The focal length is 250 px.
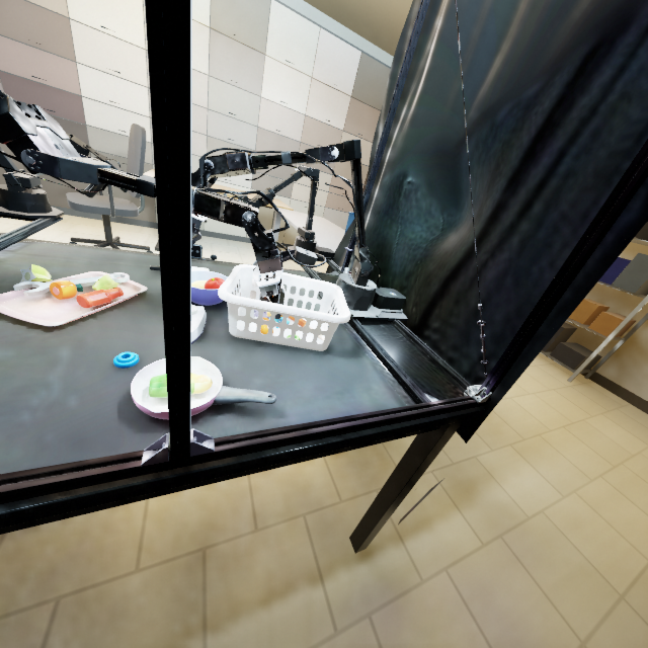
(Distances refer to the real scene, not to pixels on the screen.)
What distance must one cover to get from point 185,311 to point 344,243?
1167mm

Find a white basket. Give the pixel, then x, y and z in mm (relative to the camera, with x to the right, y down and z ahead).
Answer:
[319, 322], at (-10, -3, 539)

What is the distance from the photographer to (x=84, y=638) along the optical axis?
2.058ft

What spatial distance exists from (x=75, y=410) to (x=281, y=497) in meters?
0.897

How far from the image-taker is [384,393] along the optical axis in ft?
1.724

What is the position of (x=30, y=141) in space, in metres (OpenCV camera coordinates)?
(-0.407, -0.254, 0.354)

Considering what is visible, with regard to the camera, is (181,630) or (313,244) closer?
(181,630)

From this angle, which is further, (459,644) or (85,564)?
(459,644)

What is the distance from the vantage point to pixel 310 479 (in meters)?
1.096

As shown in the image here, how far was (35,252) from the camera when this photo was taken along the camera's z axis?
2.145ft

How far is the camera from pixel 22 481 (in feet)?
0.828

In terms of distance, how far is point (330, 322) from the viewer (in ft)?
1.772

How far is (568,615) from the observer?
916 millimetres

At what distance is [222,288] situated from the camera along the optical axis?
1.645 ft

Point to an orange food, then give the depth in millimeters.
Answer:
(56, 289), 500 millimeters

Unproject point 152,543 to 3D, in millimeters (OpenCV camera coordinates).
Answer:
(-541, 691, 802)

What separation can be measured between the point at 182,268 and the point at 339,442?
341 mm

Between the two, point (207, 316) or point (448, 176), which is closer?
point (207, 316)

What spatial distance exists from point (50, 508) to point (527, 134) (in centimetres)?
93.2
